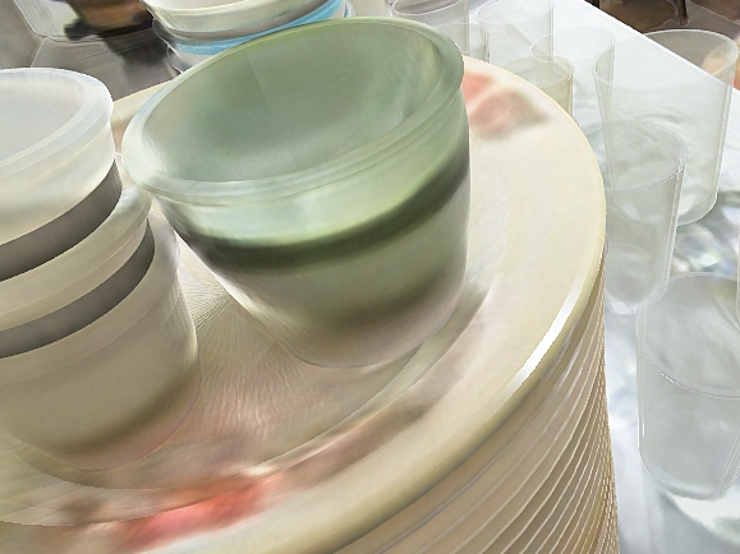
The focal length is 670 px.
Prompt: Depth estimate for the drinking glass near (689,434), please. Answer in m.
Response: About 0.235 metres

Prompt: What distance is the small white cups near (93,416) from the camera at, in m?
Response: About 0.127 metres

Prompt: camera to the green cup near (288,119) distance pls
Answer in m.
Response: About 0.162 metres

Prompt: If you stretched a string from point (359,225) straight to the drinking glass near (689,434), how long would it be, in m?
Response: About 0.178 metres

